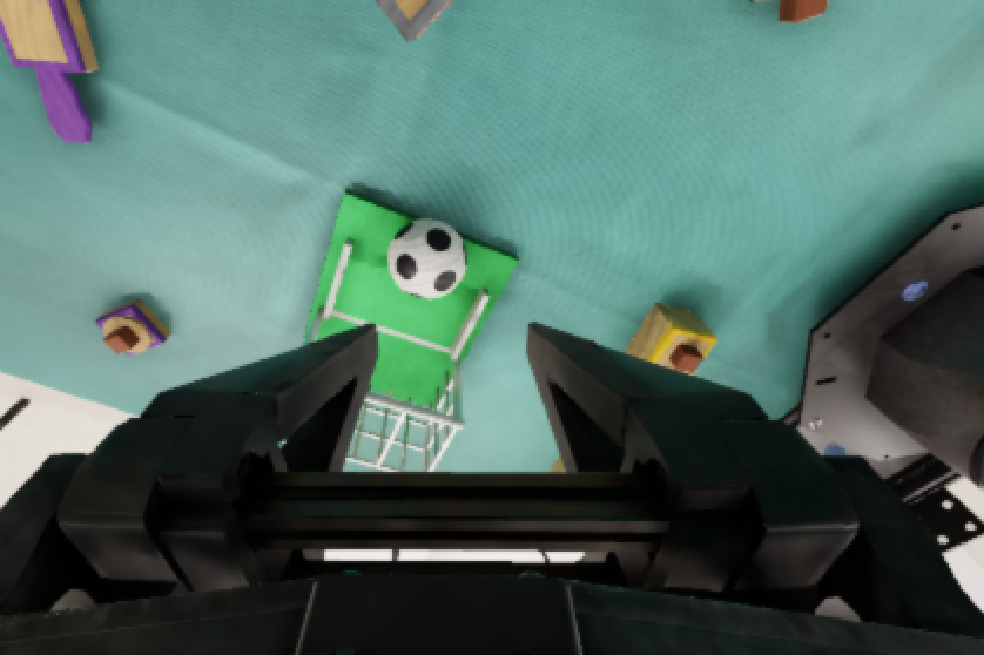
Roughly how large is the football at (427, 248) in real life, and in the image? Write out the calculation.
Physical size ≈ 4.2 cm
Edge pixels: (427, 218), (427, 298)
Apparent size = 298 − 218 = 80 px
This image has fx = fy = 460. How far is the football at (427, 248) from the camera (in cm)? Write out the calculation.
Depth = focal length × physical size / apparent size = 460 × 4.2 / 80 = 24.1 cm
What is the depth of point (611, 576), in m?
0.099
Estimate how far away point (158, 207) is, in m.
0.274
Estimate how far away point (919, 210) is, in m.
0.271
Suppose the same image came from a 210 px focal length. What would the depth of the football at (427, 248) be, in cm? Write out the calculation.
Depth = focal length × physical size / apparent size = 210 × 4.2 / 80 = 11.0 cm
